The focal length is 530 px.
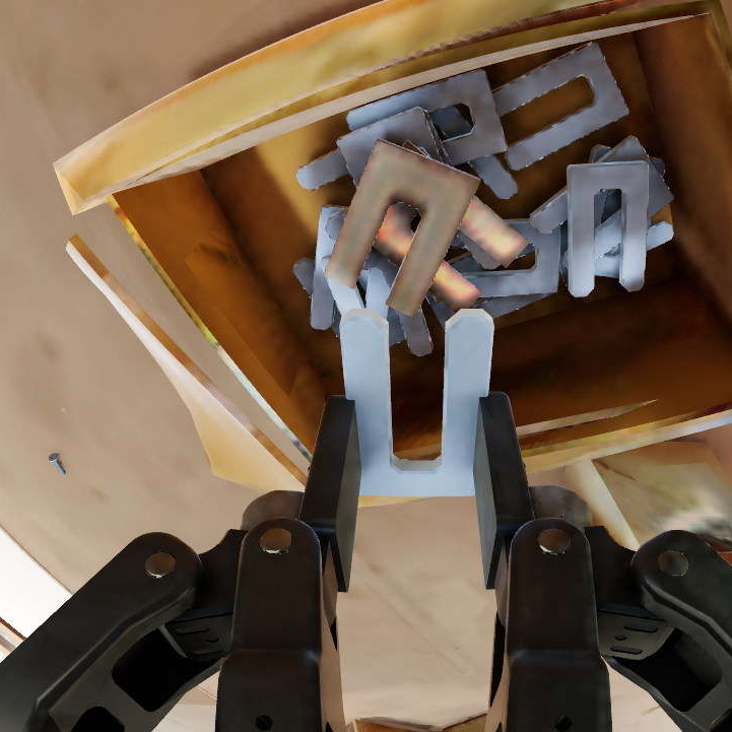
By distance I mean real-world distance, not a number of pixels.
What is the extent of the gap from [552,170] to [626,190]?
0.030 meters

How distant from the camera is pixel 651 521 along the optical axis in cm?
19.8

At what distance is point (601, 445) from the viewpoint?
0.501 feet

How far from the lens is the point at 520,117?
6.53 inches

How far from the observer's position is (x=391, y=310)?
20.8 cm

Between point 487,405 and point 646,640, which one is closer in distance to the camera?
point 646,640

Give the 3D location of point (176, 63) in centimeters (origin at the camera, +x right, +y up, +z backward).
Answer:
(-7.6, 11.3, -17.0)

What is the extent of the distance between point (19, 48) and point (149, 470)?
0.234m

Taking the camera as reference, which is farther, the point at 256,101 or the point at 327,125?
the point at 327,125

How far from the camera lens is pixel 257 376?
15.9cm

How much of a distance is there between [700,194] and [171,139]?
155 millimetres

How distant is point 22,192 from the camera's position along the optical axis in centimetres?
20.4

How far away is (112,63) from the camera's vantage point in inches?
6.72

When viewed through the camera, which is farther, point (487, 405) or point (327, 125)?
point (327, 125)

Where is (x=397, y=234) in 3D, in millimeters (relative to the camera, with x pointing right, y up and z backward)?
(10, 44, -170)

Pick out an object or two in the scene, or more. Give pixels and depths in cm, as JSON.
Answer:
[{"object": "u-shaped packer", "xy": [465, 385], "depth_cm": 10.7}]

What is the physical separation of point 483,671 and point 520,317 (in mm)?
360

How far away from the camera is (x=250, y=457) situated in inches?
6.83
